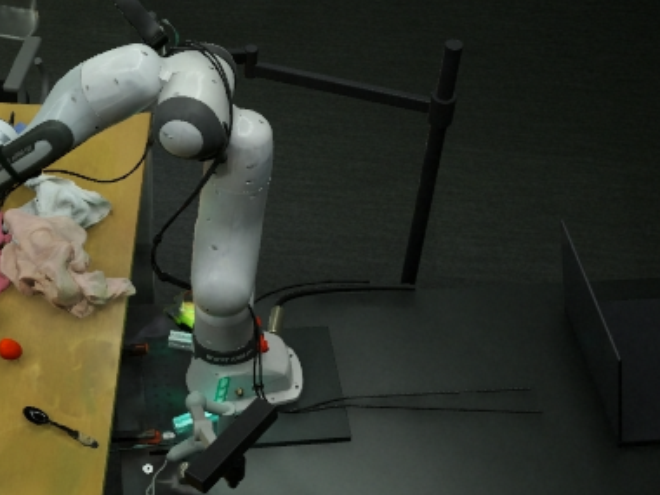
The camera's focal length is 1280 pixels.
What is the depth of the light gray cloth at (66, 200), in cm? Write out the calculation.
Real span ≈ 15.7 cm
Opposite edges: (36, 193), (109, 212)
Span in pixels = √((109 − 36)² + (212 − 193)²) = 75 px
Distance = focal length × real span / span in pixels = 1280 × 15.7 / 75 = 267.9 cm
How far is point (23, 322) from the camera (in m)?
2.48
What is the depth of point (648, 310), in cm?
264.6
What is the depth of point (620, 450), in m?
2.42
